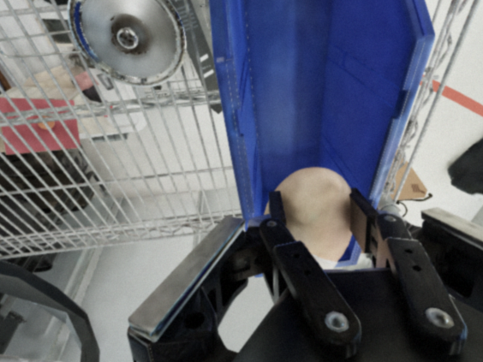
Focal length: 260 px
1. Which way is the silver pot lid at (143, 55) from the fingertips, left or right, and how far?
0.143 m left.
2. Is the silver pot lid at (143, 55) higher or lower than the gripper's aim point in the wrist camera, and by what distance?
0.099 m up.
3. Tell me whether the jaws would still fall short of the silver pot lid at (143, 55) once pushed 0.16 m along their axis. Return a boolean.
False
